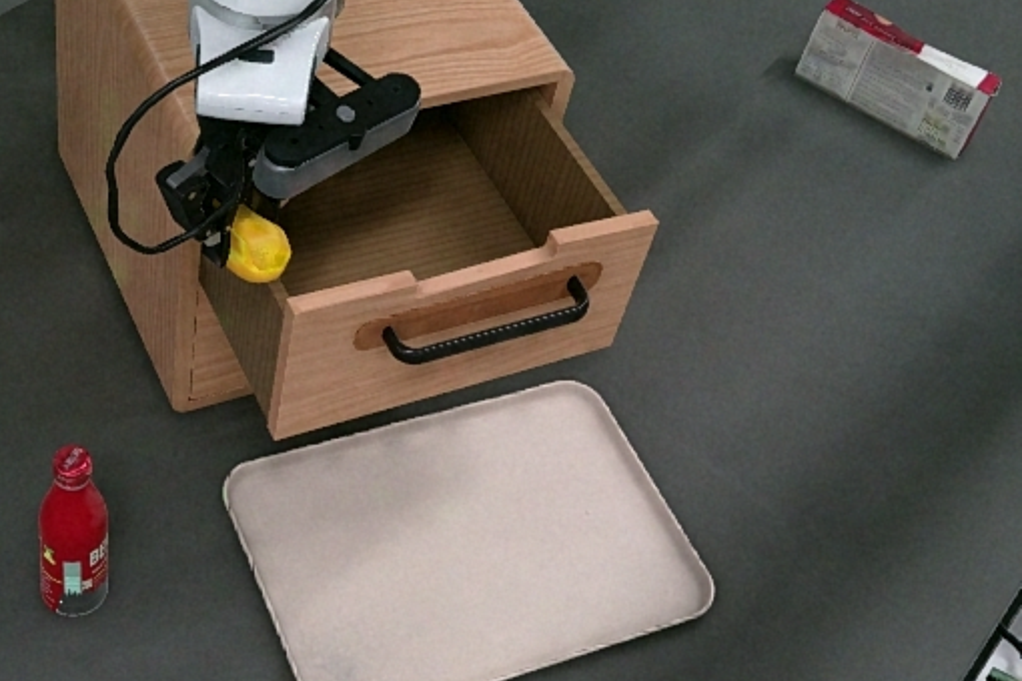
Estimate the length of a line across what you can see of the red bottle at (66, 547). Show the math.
Actual span ≈ 5.2 cm
Edges: (40, 547), (107, 547)
Span in pixels = 107 - 40 = 67 px
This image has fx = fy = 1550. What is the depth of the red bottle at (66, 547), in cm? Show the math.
Depth = focal length * actual span / span in pixels = 1550 * 5.2 / 67 = 120.3 cm
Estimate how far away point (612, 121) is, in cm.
176.3
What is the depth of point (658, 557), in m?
1.369
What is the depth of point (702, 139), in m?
1.763
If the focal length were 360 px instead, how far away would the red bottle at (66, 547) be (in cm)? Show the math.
Depth = focal length * actual span / span in pixels = 360 * 5.2 / 67 = 27.9 cm
